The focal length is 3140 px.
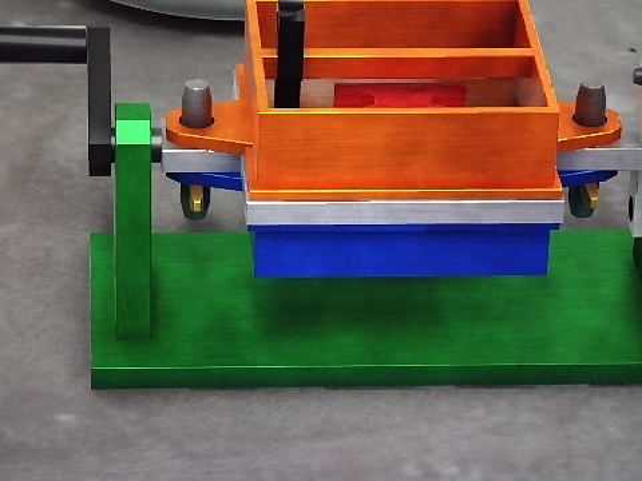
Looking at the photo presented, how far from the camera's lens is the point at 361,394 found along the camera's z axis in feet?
4.070

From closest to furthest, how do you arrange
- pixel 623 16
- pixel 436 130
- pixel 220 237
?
pixel 436 130 → pixel 220 237 → pixel 623 16

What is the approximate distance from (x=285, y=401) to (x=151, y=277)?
0.092m

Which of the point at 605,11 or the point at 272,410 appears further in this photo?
the point at 605,11

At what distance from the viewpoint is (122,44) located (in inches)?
58.73

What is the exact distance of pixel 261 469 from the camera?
1194 millimetres

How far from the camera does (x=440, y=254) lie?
121.5cm

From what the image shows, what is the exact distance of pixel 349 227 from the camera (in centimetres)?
120.3

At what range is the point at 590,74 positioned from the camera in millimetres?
1482

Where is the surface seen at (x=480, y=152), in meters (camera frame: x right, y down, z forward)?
(0.061, -0.033, 1.194)

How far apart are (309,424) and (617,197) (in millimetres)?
229

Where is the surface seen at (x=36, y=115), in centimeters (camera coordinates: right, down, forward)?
(-12.9, -5.7, 142.9)

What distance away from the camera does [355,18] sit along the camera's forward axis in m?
1.271

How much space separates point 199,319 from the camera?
4.144ft

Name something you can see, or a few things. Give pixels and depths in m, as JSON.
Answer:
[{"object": "drag box", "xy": [379, 258], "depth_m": 1.214}, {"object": "stand", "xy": [601, 334], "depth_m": 1.264}, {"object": "black hooked bar", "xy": [284, 43], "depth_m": 1.213}, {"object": "cope", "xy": [494, 146], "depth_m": 1.193}]

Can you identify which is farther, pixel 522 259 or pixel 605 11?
pixel 605 11

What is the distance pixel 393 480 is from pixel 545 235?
0.368 feet

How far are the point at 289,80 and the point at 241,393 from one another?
125mm
